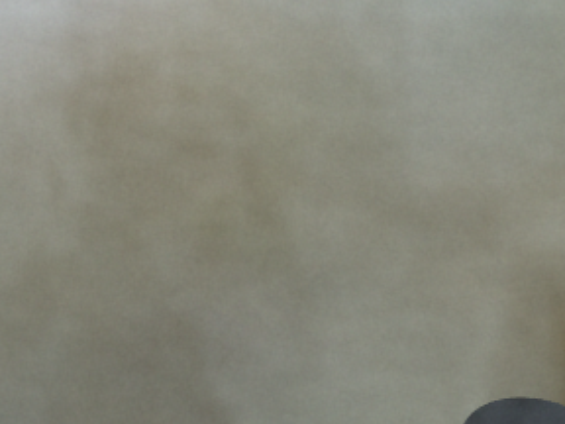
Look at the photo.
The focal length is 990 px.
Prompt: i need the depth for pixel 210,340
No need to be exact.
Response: roughly 22 cm

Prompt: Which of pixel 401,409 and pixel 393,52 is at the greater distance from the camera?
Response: pixel 393,52

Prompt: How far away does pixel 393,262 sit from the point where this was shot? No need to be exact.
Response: roughly 23 cm

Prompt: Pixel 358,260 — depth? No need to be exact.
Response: roughly 23 cm

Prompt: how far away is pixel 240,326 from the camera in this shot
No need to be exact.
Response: roughly 22 cm

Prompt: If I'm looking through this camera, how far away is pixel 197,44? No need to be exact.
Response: roughly 25 cm

